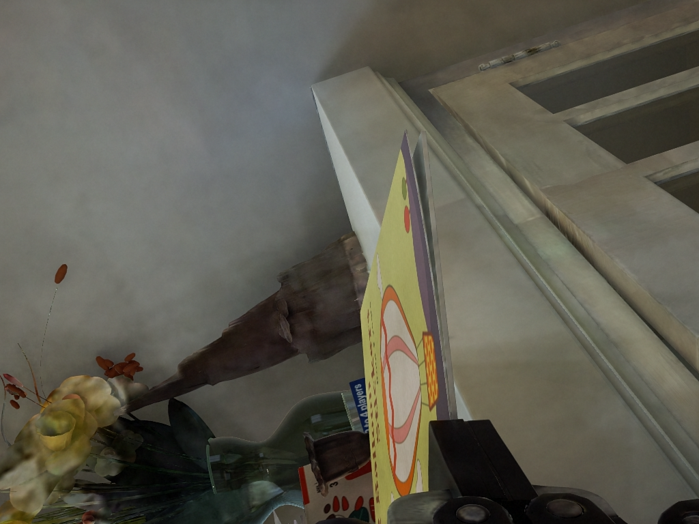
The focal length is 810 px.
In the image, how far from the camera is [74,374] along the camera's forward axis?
0.932 meters

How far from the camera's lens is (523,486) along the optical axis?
134 millimetres

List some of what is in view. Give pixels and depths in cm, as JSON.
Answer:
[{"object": "sticker book", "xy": [408, 346], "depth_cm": 21.3}, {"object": "dark brown container", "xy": [339, 461], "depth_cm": 48.3}]

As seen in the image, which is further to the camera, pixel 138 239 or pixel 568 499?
pixel 138 239

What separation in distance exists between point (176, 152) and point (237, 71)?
10.4 centimetres

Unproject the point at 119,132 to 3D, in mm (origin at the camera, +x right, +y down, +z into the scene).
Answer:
(-227, -128, 801)

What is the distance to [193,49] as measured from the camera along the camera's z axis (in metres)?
0.776

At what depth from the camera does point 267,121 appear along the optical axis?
82.4 centimetres

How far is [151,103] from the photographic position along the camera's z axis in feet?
2.601

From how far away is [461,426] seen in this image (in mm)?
159

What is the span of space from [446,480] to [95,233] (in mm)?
764

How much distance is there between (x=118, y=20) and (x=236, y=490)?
1.592ft

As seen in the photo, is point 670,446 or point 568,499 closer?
point 568,499

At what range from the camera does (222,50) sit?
0.782 meters

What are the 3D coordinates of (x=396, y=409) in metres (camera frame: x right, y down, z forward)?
(0.014, 0.043, 0.239)

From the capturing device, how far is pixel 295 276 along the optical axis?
2.719ft

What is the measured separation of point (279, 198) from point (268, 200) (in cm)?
1.2

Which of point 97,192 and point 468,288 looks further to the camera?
point 97,192
